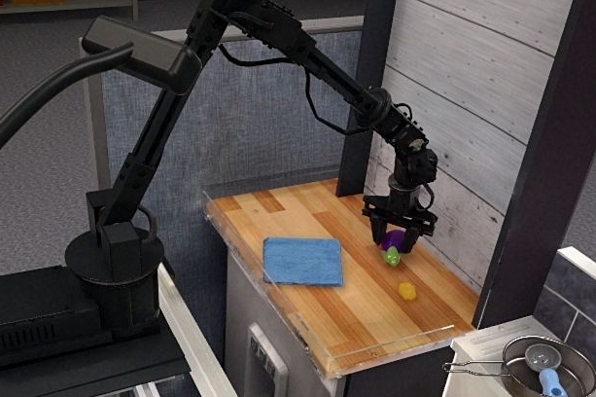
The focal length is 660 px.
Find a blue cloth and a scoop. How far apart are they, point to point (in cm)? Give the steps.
Blue cloth: at (306, 268), depth ≈ 87.5 cm
Scoop: at (546, 355), depth ≈ 74.4 cm
Gap across the image ≈ 27.6 cm
Depth gap = 87.5 - 74.4 = 13.1 cm
Distance = √(gap across the image² + depth gap²) = √(27.6² + 13.1²) = 30.6 cm
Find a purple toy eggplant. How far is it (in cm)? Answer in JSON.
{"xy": [391, 251], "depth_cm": 88.4}
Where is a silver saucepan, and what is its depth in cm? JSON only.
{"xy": [513, 371], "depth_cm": 73.8}
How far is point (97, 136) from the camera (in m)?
0.930
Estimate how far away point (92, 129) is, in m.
0.925
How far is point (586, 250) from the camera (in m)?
2.072
